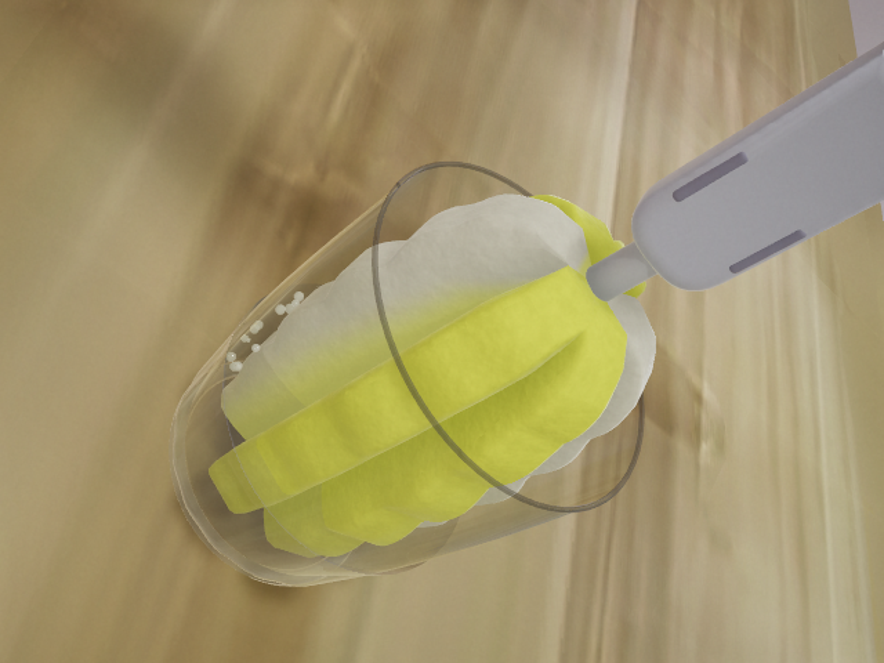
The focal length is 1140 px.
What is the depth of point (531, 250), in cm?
20.5
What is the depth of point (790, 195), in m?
0.181
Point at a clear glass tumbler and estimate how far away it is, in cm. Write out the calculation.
Location: (275, 486)
Endpoints: (305, 261), (468, 549)
Span in the image = √((468 − 305)² + (549 − 261)²) = 331 px
Real span ≈ 6.4 cm
Distance = focal length × real span ÷ span in the image = 1140 × 6.4 ÷ 331 = 22.0 cm
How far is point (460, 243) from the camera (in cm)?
20.9
